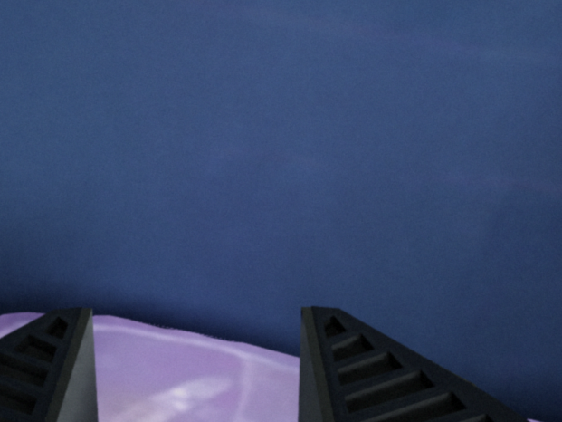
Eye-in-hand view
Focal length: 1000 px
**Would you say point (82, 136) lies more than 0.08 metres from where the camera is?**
Yep

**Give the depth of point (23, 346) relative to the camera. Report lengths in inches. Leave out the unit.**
4.2

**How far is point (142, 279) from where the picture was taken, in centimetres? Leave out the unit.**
19.7

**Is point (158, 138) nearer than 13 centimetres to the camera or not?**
Nope

